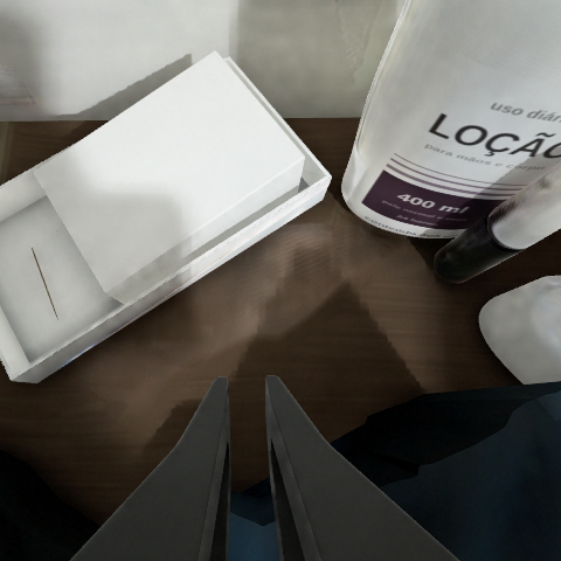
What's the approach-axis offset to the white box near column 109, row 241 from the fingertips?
86 millimetres
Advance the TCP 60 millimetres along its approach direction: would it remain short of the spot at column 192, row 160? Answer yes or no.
yes
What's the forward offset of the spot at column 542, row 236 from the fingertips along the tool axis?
56 millimetres
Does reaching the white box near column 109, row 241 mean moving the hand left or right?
left
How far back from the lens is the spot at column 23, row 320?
205 millimetres
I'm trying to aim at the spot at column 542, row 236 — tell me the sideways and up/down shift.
right by 106 millimetres; up by 22 millimetres
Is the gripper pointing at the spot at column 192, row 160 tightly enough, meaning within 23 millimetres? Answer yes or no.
no
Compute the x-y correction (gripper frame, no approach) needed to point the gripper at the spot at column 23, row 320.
left by 106 millimetres; down by 37 millimetres
